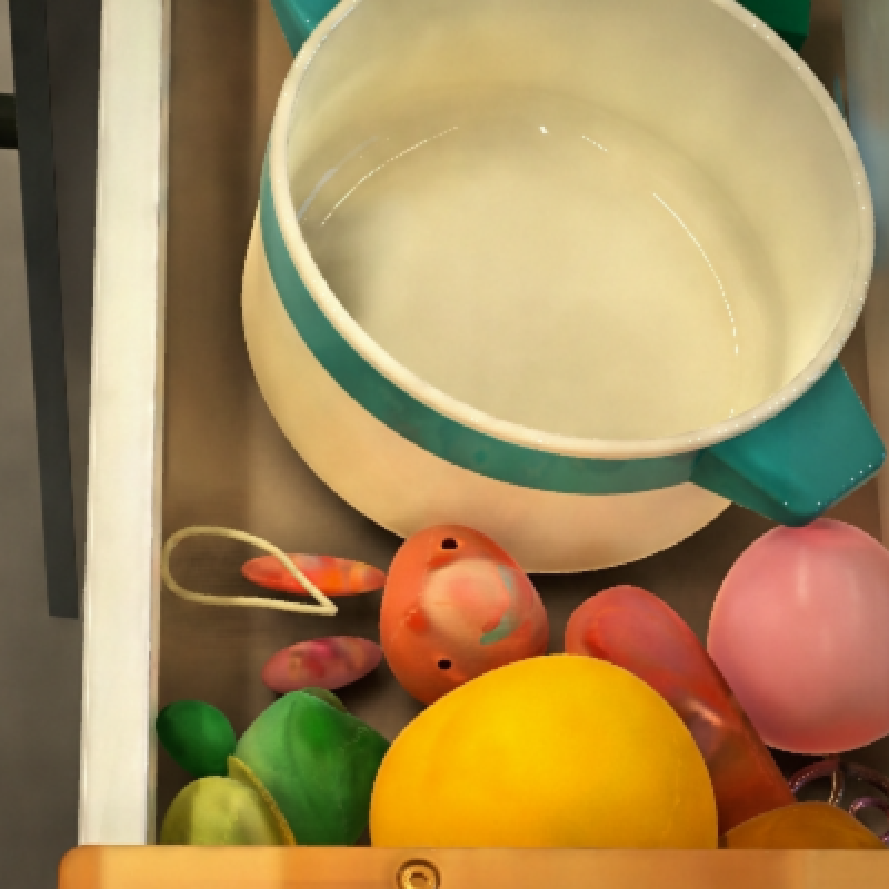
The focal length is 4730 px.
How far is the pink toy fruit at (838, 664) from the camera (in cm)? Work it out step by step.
Real size ≈ 4.6 cm
Opposite edges: (759, 537), (884, 737)
Size in pixels = √((884 - 759)² + (737 - 537)²) = 236 px
Distance = focal length × real size / size in pixels = 4730 × 4.6 / 236 = 92.2 cm
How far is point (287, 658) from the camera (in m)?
0.932
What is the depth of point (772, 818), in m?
0.895
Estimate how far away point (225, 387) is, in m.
0.974
